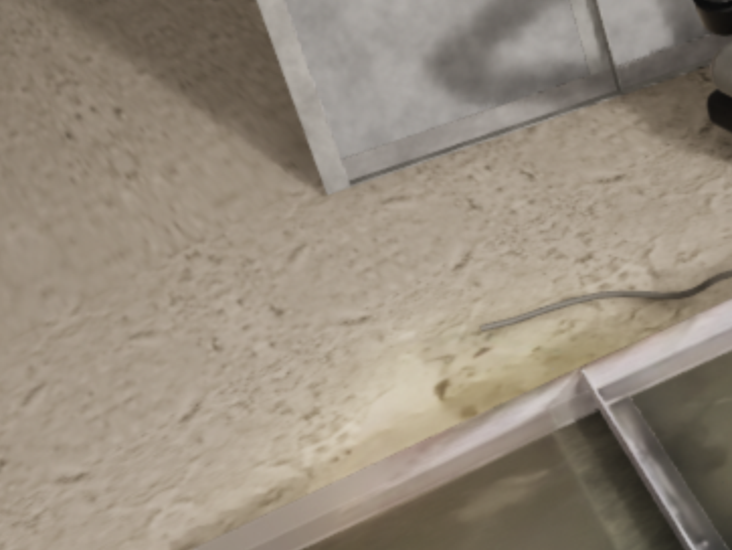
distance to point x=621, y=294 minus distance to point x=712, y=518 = 0.48 meters.
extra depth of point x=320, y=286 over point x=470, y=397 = 0.35 meters.
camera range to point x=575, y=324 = 2.16 meters.
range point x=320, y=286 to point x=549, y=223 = 0.43 meters.
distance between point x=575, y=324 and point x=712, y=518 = 0.53 meters.
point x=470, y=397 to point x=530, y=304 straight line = 0.22 meters.
